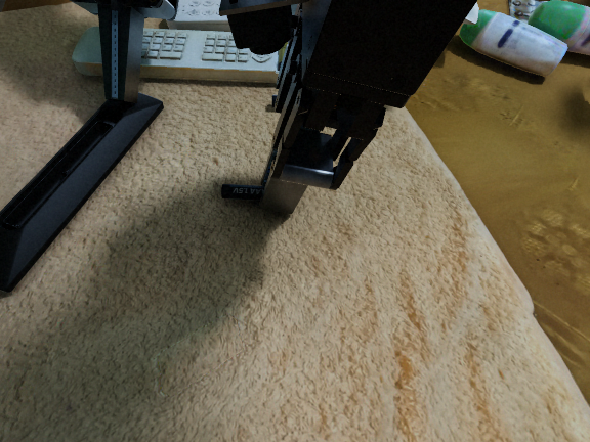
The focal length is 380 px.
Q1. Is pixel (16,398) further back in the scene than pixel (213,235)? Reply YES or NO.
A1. NO

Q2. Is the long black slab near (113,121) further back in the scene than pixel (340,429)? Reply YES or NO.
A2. YES

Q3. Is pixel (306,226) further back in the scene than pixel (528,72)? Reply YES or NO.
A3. NO

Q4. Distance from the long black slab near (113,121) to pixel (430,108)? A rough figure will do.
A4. 10in

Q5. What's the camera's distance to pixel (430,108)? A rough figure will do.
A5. 13in

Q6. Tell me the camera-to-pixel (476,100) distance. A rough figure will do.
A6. 14in

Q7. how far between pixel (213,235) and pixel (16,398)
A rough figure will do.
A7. 5in

